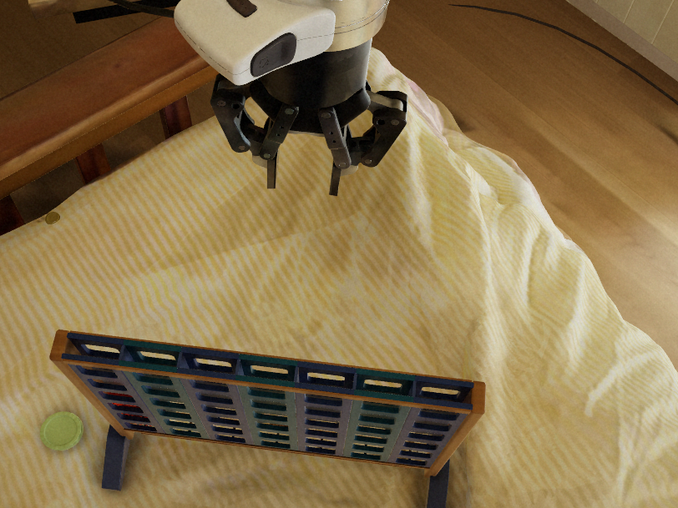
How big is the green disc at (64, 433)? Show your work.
True size ≈ 3.3 cm
Opposite edges: (47, 417), (75, 444)
Size in pixels = √((75 - 47)² + (444 - 417)²) = 39 px
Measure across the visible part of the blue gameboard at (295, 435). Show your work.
True size ≈ 25.8 cm
Opposite edges: (97, 411), (451, 454)
Size in pixels = √((451 - 97)² + (454 - 411)²) = 357 px
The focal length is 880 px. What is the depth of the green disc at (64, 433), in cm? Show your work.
Distance = focal length × true size / size in pixels = 880 × 3.3 / 39 = 74.5 cm
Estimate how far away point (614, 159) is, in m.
1.878
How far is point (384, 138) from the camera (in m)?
0.628
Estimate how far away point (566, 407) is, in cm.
70.3
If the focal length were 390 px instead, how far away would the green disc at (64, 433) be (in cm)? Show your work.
Distance = focal length × true size / size in pixels = 390 × 3.3 / 39 = 33.0 cm
